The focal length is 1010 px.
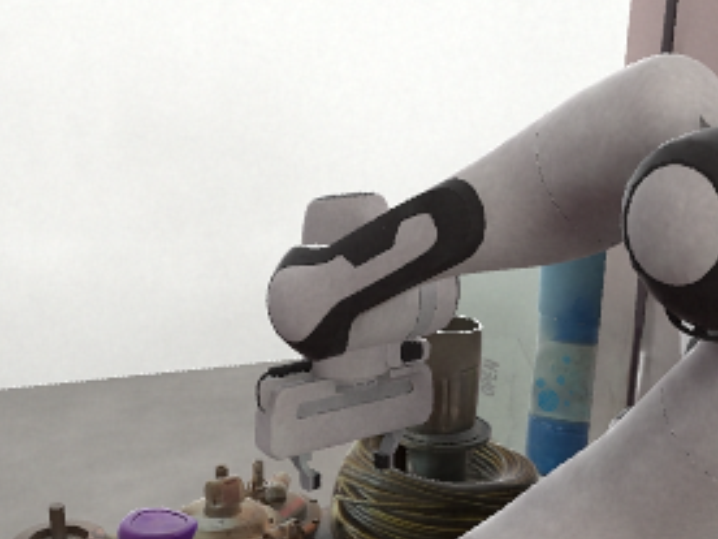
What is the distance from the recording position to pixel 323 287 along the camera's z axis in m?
0.83

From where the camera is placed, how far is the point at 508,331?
326.1 centimetres

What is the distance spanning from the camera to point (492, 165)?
0.73 meters

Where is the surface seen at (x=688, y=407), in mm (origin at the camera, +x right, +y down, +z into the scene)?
(209, 87, 620)

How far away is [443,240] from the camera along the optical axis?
29.14 inches

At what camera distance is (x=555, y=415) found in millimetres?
2336

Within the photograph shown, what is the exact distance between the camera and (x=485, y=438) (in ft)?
4.86

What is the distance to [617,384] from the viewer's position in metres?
2.16

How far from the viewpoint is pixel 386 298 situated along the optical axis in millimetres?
797

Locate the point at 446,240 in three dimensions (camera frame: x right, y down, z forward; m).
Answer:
(0.065, -0.020, 0.739)

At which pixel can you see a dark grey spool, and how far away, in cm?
[427,462], 149.3 cm
